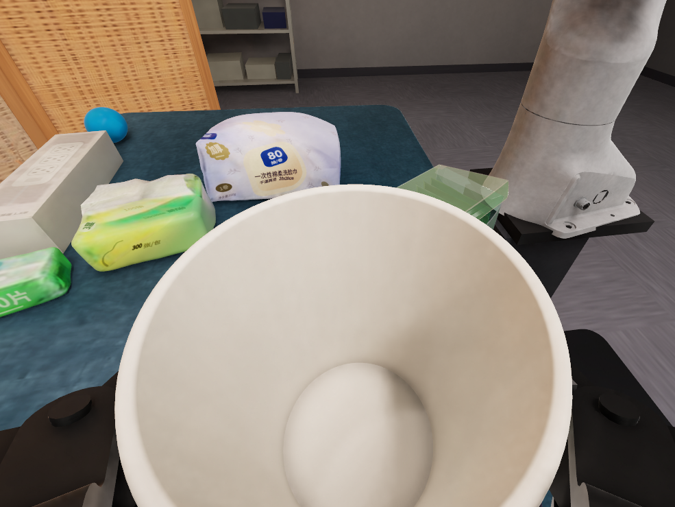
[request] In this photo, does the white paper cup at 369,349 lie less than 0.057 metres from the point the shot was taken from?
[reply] no
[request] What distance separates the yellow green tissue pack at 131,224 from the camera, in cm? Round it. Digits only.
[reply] 40
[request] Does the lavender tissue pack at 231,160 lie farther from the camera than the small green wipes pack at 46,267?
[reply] yes
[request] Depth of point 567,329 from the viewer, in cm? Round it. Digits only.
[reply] 117
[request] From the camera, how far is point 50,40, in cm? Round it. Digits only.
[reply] 87
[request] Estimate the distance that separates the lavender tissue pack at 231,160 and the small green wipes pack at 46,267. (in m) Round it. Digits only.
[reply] 0.24
